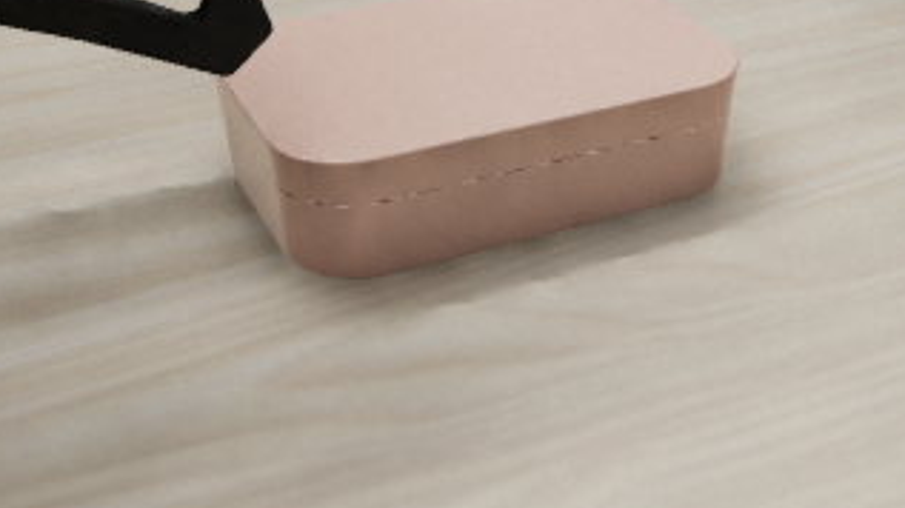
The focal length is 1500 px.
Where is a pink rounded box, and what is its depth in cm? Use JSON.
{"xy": [421, 152], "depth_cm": 34.3}
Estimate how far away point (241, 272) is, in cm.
35.8
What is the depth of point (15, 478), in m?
0.29
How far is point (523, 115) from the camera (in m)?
0.36
